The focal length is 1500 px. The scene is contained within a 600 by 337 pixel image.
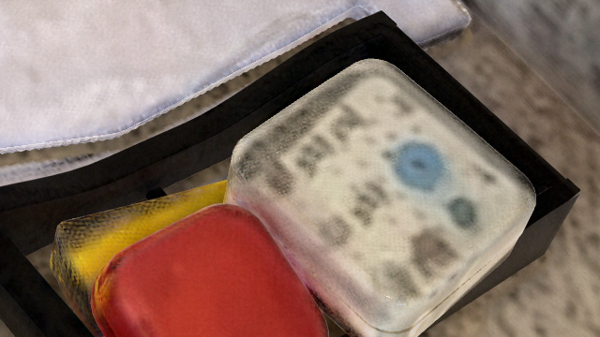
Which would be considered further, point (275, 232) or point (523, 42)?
point (523, 42)

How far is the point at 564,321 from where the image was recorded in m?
0.429

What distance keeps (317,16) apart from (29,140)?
0.362 feet

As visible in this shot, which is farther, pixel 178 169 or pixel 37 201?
pixel 178 169

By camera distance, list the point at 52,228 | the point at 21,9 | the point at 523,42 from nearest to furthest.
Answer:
1. the point at 52,228
2. the point at 21,9
3. the point at 523,42

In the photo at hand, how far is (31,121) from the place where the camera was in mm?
422

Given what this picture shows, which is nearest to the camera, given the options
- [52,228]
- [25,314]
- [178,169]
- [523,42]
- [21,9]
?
[25,314]

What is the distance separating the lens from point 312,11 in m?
0.482

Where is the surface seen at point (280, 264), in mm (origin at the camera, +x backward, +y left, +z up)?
(-370, 5, -24)

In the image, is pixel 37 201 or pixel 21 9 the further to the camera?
pixel 21 9

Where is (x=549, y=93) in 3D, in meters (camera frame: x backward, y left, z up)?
(-0.497, -0.082, 0.025)

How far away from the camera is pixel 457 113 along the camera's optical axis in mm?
439

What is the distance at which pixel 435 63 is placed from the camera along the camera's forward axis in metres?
0.446

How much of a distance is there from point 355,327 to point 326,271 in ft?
0.052

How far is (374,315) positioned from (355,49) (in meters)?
0.107

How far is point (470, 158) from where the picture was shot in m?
0.389

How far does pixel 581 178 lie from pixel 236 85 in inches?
4.42

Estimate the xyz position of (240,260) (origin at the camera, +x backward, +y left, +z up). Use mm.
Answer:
(-366, 14, -22)

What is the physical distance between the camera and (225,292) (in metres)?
0.361

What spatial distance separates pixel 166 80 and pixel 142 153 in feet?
0.143

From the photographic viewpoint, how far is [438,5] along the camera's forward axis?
49.8 centimetres

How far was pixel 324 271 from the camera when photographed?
0.369 m

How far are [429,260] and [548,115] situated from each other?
13.7cm
